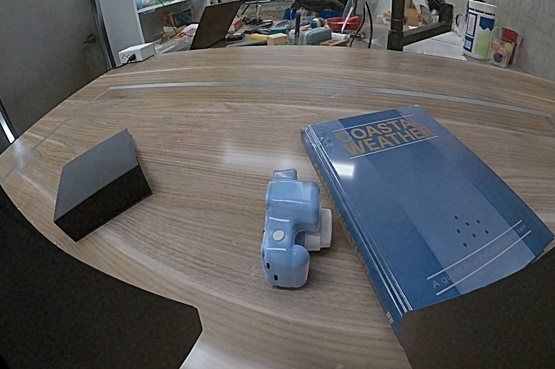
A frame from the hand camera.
Question: Are the gripper fingertips closer than 20 centimetres to the spot at pixel (386, 197)? Yes or no?
Answer: yes

Question: Tell me how much farther the gripper must advance to line up with the black rectangular block near (104, 197).
Answer: Ignoring sideways offset, the black rectangular block near (104, 197) is ahead of the fingertips along the approach axis by 13.0 centimetres.

Question: Find the left/right offset of the black rectangular block near (104, 197) relative to the tips of the gripper.
Answer: The left/right displacement of the black rectangular block near (104, 197) relative to the tool tip is 21.3 centimetres left.

Question: how far left-right is the spot at pixel (495, 279) relative to the hand
Answer: The side-to-side move that centers the gripper on the spot at pixel (495, 279) is 13.4 centimetres right.

Question: Along the line the hand is pointing, how far ahead of the fingertips does the spot at pixel (224, 183) lie?
Answer: The fingertips would draw level with the spot at pixel (224, 183) after a forward move of 18.7 centimetres.

Question: How much farther forward along the gripper's pointing direction is the spot at pixel (495, 279) than the fingertips?
Answer: Along the gripper's pointing direction, the spot at pixel (495, 279) lies ahead of the fingertips by 6.1 centimetres.

Question: Which way to the spot at pixel (224, 183) from the tool tip, left or right?
Answer: To bring the tool in line with the spot at pixel (224, 183), nudge it left.

